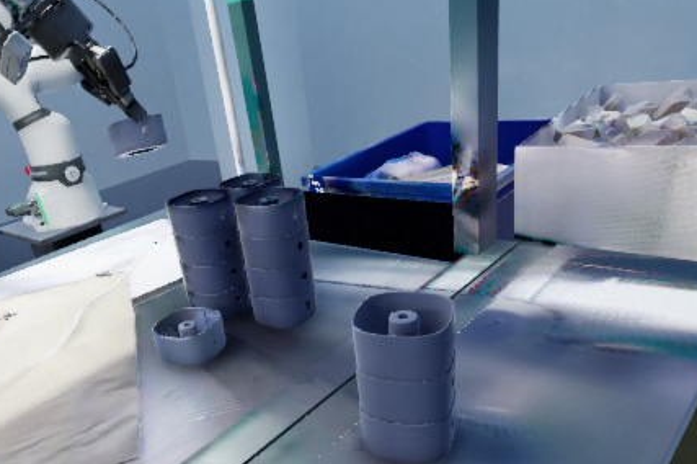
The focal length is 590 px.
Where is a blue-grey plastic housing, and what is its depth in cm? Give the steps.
Pixel: (119, 139)
Endpoints: (109, 142), (164, 128)
Span in pixels = sqrt((164 - 109)**2 + (142 - 128)**2) = 57 px
True span ~ 8.3 cm
Distance = focal length * true span / span in pixels = 590 * 8.3 / 57 = 85.9 cm
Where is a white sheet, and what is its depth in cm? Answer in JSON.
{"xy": [108, 257], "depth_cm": 115.6}
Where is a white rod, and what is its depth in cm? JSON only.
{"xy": [235, 133], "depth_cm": 116.6}
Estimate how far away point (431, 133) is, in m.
1.599
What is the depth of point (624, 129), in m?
1.063
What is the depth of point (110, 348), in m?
0.817
